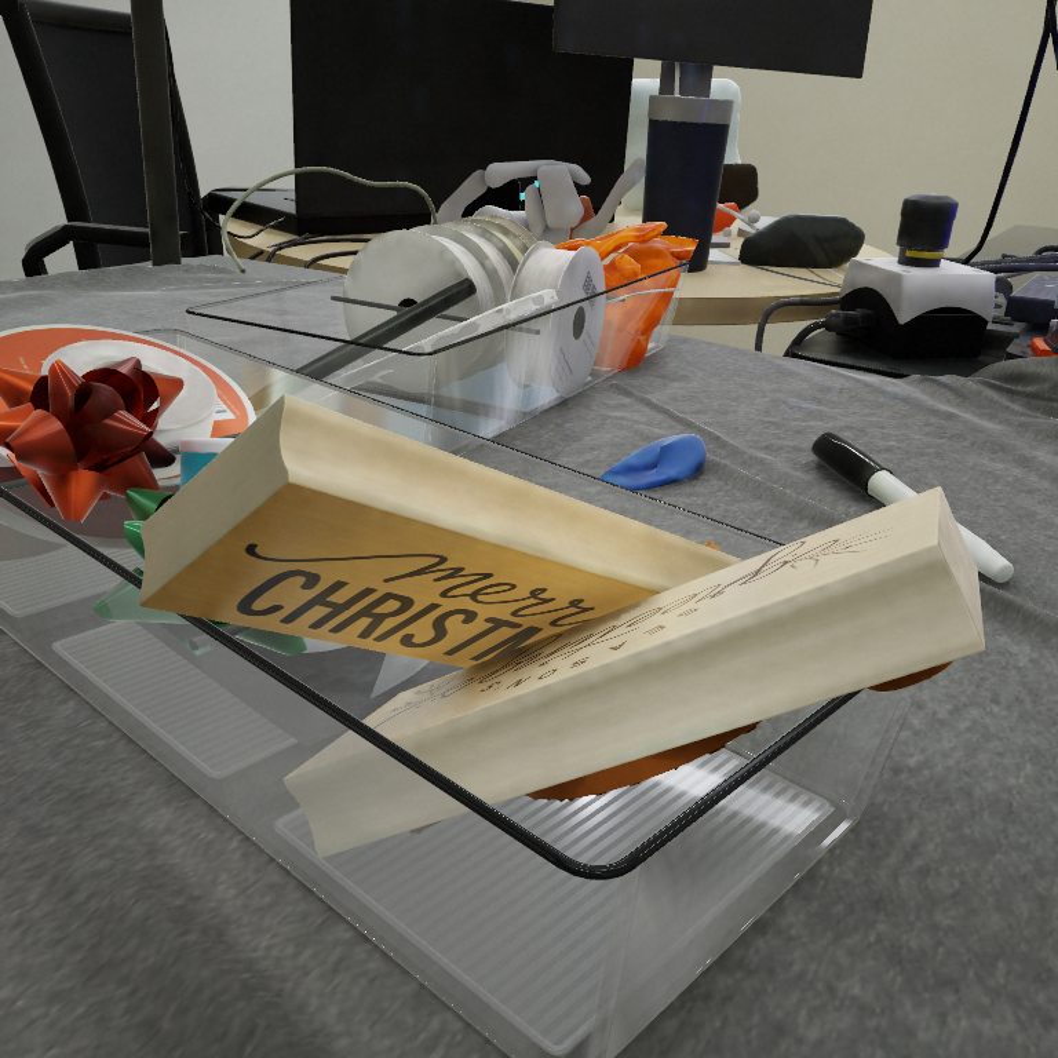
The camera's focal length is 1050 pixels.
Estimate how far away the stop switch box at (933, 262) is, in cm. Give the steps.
Actual size: about 11.5 cm
Edges: (893, 359), (958, 204)
Apparent size = sqrt((958 - 893)^2 + (359 - 204)^2) = 168 px
Distance = focal length * actual size / apparent size = 1050 * 11.5 / 168 = 71.9 cm
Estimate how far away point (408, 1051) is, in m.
0.185
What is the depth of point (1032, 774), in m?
0.276
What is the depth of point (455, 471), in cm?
19.9
